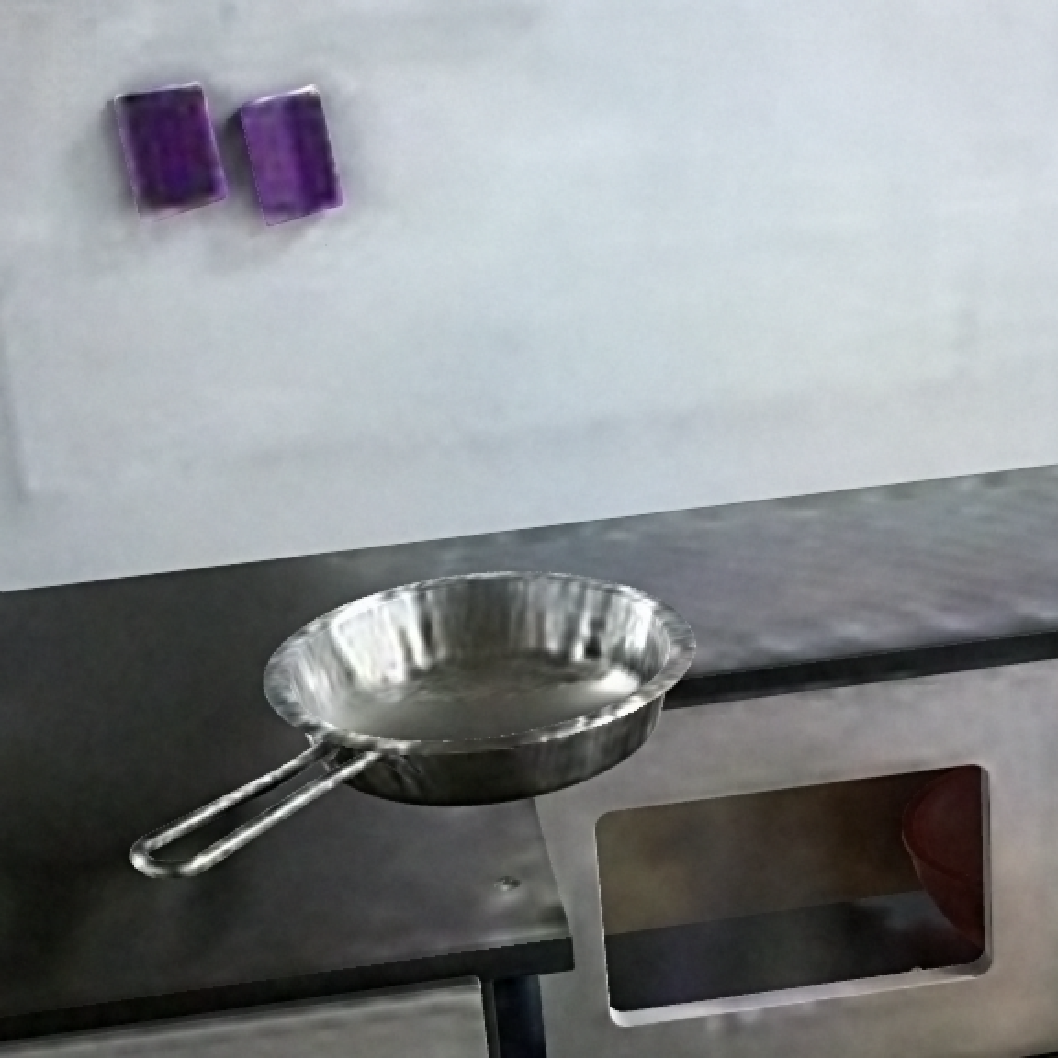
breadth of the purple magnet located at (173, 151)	1.5 inches
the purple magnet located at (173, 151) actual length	2.1 inches
